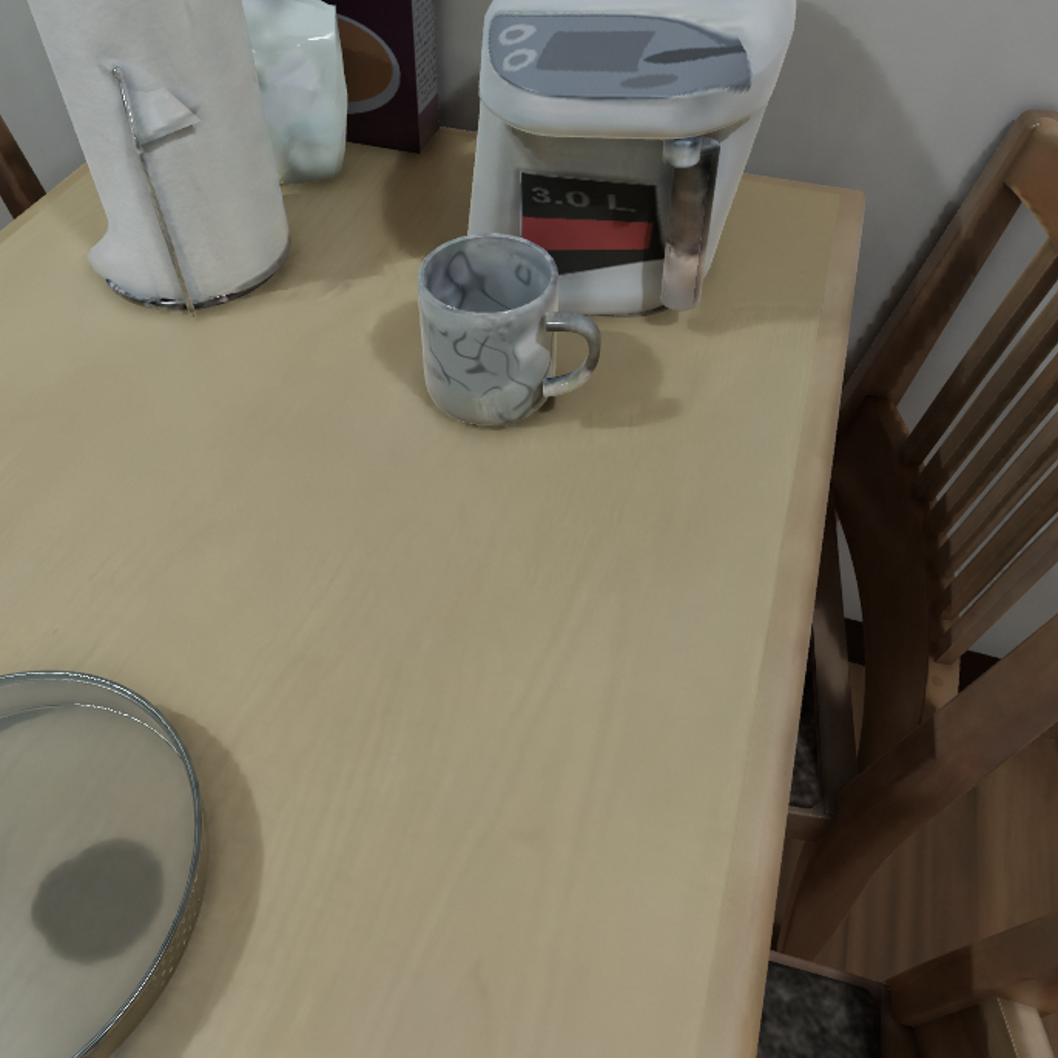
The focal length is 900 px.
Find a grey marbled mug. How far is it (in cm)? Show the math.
Position in the image: (497, 380)
Endpoints: (502, 234), (518, 420)
Size in the image = sqrt((518 - 502)^2 + (420 - 234)^2) = 187 px
Real size: about 13.1 cm
Depth = focal length * real size / size in the image = 900 * 13.1 / 187 = 63.0 cm
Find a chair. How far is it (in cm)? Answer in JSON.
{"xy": [941, 742], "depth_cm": 63.7}
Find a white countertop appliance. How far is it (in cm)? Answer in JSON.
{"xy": [634, 210], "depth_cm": 66.2}
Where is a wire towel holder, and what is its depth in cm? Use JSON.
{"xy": [116, 73], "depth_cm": 60.1}
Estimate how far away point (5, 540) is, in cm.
58.7
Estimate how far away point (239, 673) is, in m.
0.52
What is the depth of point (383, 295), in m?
0.75
